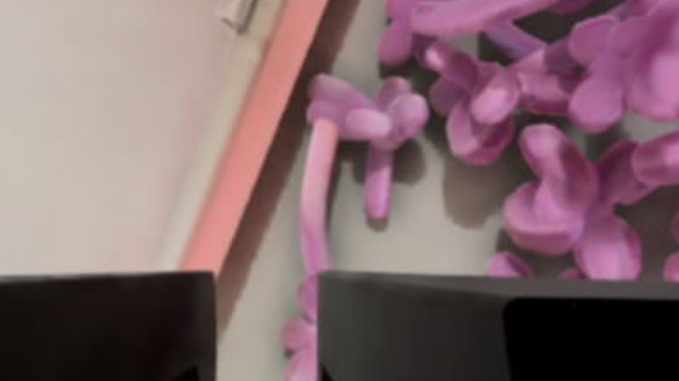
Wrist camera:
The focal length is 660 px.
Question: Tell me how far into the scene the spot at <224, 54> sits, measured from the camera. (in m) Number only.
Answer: 0.185

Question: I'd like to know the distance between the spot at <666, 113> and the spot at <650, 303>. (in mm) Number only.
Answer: 98

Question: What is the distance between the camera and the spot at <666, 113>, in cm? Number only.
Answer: 12.3

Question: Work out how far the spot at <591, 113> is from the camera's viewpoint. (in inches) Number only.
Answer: 5.3

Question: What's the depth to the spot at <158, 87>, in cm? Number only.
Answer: 18.0

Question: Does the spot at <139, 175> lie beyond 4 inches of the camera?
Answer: Yep

